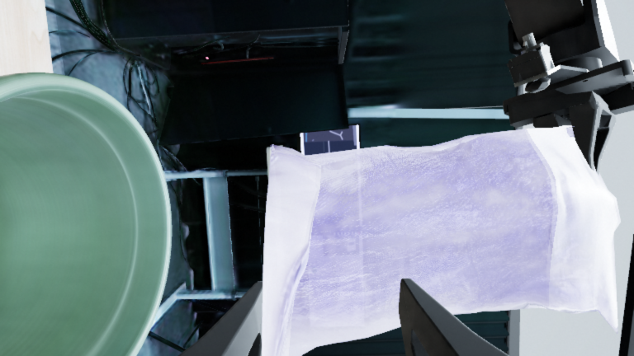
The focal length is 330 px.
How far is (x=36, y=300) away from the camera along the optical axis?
292 millimetres

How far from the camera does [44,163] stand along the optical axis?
29.4 centimetres

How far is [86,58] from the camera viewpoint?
1.385 meters

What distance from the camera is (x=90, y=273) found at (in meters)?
0.308

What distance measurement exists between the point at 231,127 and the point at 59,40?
32.77 inches

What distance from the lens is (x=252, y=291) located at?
0.095m

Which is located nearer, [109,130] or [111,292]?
[109,130]

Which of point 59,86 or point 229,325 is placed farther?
point 59,86

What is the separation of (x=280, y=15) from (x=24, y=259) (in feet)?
4.496

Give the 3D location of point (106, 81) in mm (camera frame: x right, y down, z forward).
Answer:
(-957, -436, 1504)

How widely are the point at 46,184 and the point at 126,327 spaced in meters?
0.152

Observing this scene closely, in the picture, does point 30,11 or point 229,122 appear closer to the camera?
point 30,11

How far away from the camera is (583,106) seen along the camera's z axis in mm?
293

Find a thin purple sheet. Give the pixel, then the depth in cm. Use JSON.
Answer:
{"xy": [470, 246], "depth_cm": 19.1}

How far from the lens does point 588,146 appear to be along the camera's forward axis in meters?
0.298

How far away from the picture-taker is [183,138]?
187.4 centimetres

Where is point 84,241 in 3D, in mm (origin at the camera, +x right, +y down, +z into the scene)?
(-222, 60, 317)

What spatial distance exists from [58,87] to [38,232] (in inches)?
7.60
